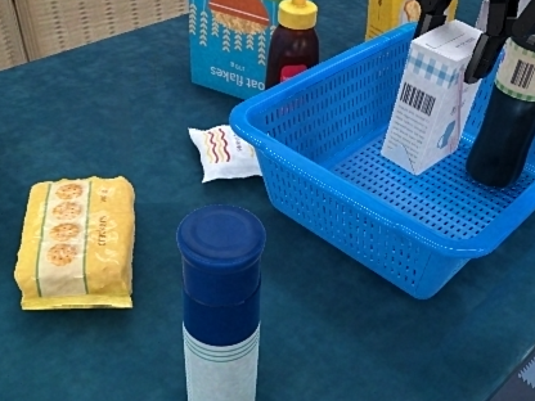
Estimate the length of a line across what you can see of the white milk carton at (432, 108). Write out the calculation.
Physical size ≈ 12.5 cm
Opposite edges: (414, 174), (457, 20)
Apparent size = √((457 − 414)² + (174 − 20)²) = 160 px
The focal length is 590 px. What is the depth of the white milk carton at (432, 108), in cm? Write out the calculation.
Depth = focal length × physical size / apparent size = 590 × 12.5 / 160 = 46.1 cm
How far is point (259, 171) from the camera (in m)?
0.631
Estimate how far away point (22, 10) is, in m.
1.244
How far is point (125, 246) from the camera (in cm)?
49.8
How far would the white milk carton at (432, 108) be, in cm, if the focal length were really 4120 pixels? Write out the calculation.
Depth = focal length × physical size / apparent size = 4120 × 12.5 / 160 = 321.9 cm
